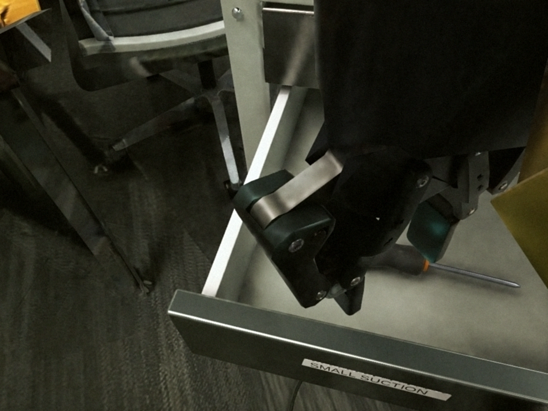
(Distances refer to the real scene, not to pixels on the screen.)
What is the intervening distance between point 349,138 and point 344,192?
0.019 meters

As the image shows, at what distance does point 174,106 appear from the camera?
152.0 centimetres

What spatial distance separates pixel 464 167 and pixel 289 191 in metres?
0.066

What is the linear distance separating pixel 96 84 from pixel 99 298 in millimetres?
527

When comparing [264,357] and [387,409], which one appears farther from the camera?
[387,409]

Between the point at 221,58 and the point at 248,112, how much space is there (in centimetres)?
133.1

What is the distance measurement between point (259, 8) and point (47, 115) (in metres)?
1.429

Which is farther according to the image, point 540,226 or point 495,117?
point 495,117

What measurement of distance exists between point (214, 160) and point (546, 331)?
1.129 meters

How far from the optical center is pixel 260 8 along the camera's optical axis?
0.342m

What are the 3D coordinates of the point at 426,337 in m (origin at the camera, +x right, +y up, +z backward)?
(0.113, -0.099, -0.326)

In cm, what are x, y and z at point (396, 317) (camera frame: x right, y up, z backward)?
(9.5, -8.6, -33.7)

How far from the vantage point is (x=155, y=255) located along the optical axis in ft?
3.829

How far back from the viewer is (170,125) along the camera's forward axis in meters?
1.352

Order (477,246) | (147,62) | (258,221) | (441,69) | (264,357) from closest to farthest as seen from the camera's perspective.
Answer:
(441,69), (258,221), (264,357), (477,246), (147,62)

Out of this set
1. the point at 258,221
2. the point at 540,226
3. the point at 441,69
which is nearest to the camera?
the point at 540,226

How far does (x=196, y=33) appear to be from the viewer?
846 mm

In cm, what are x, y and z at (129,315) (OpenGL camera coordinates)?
(-35.2, -26.9, -106.9)

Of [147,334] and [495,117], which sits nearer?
[495,117]

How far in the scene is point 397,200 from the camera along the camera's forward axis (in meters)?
0.147

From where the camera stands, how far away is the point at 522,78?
0.093 metres

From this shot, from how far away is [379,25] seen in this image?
0.092m

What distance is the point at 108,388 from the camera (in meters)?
0.969
